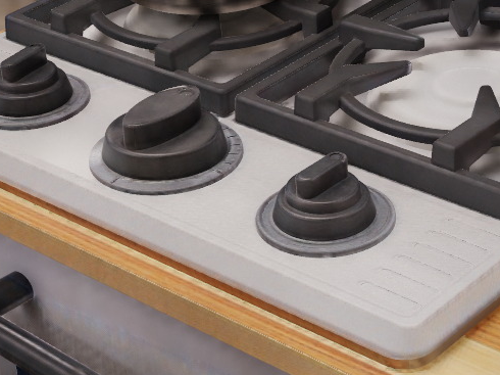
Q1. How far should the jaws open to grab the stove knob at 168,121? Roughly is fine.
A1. 5 cm.

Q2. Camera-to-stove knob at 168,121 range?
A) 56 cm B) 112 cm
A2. A

